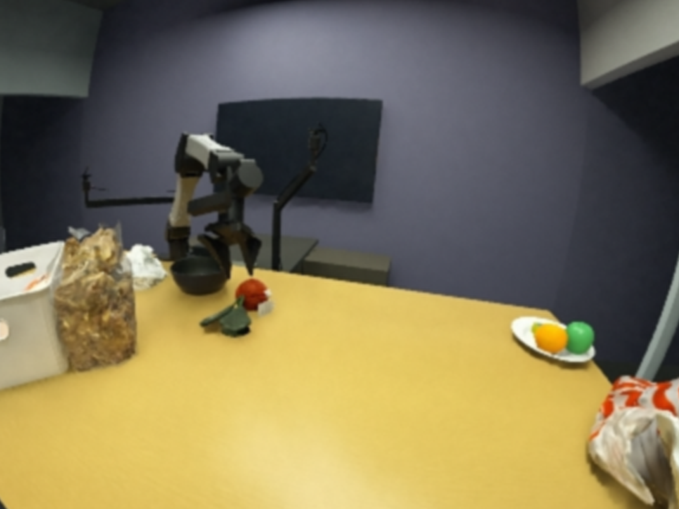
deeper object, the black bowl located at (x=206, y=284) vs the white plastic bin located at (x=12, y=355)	the black bowl
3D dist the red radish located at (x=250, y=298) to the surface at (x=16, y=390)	526 millimetres
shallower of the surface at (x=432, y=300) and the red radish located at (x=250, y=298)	the red radish located at (x=250, y=298)
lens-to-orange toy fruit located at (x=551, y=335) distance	550 millimetres
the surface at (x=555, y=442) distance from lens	327 millimetres
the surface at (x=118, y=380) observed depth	402 millimetres
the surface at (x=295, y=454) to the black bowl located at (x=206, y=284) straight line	513 millimetres
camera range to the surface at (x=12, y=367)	302 millimetres
